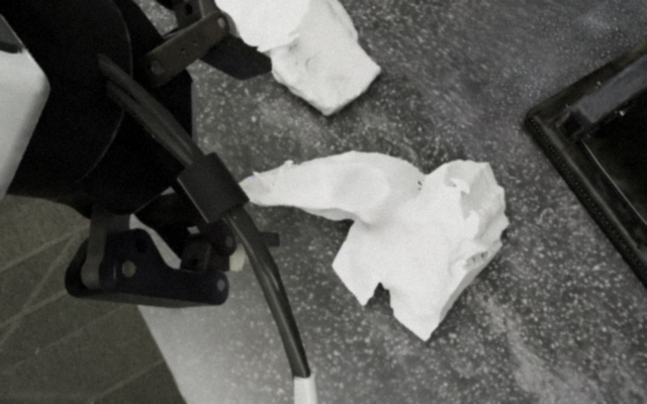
Input: Does the surface at (110, 322) or the surface at (538, 330) sit farther from the camera?
Output: surface at (110, 322)
Input: The surface at (193, 199) is it farther from camera than the crumpled white paper at (400, 235)? Write 1 for yes and 0 for no.
Output: 0
Input: in the picture how much farther away the surface at (13, 339) is than the surface at (531, 366)
(Unit: metres) Digits only.
Output: 0.780
Input: How far is the surface at (218, 149) from where the picture was taken? (Unit: metres) Digits only.
Output: 0.403
Input: How far into the scene is the surface at (405, 78), counting from the camera? (Unit: metres) Digits only.
Output: 0.433
